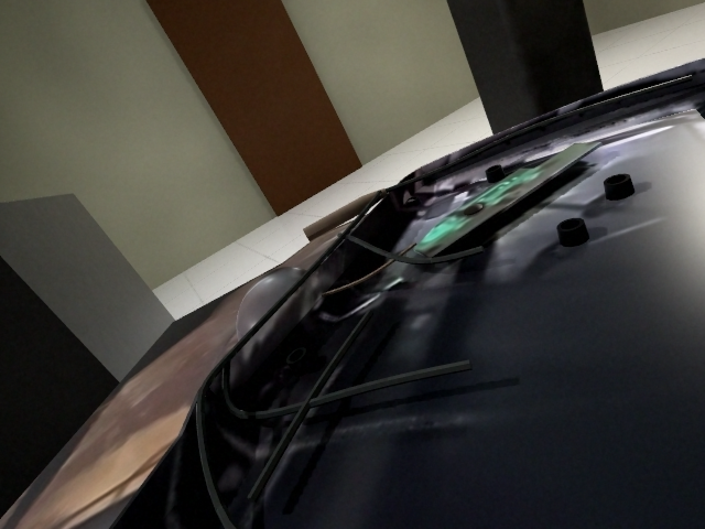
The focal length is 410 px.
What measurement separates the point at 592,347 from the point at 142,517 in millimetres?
142

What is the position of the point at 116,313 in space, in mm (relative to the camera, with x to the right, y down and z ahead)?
(-548, 114, 960)

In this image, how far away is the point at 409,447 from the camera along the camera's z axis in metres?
0.12

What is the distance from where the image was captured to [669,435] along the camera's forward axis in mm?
89

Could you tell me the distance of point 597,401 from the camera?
0.339ft

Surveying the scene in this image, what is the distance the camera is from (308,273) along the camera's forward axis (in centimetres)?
20.8

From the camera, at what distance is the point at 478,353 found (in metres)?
0.14

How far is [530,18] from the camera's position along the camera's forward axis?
1.998ft

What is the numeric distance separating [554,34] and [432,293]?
635 mm

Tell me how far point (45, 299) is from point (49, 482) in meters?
0.51

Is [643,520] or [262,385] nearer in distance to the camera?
[643,520]

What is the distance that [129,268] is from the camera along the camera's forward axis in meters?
1.47

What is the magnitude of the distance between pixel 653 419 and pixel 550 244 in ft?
0.29

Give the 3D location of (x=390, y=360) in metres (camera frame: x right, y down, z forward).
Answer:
(0.014, 0.036, 0.155)

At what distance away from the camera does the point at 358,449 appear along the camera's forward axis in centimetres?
12.7

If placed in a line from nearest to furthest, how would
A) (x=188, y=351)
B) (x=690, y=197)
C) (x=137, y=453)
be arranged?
(x=690, y=197) < (x=137, y=453) < (x=188, y=351)

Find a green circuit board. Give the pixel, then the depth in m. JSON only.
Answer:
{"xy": [519, 184], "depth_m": 0.212}

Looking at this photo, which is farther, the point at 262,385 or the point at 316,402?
the point at 262,385
